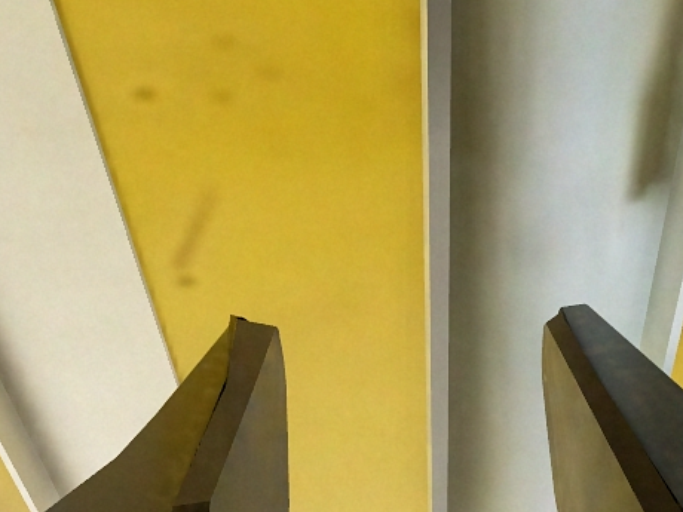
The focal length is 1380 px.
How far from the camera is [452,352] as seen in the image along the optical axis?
8.62 inches

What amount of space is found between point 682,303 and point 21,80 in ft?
0.301

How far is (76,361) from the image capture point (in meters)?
0.221

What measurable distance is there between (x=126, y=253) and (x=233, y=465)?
9.9 cm

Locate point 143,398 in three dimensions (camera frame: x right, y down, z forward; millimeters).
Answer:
(-33, 23, 230)

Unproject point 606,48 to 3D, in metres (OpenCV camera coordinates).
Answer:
(0.032, -0.025, 0.166)

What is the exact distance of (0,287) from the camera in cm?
20.5

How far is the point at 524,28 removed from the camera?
0.163 m

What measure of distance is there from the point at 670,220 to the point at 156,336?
80mm

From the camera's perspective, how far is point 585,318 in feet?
0.443

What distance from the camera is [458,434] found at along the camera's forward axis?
0.239 metres

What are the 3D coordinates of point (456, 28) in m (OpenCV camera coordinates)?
(0.014, -0.027, 0.163)

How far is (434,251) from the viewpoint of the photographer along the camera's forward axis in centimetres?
16.1

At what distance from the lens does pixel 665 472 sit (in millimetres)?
95

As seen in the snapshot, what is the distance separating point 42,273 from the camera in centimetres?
20.2
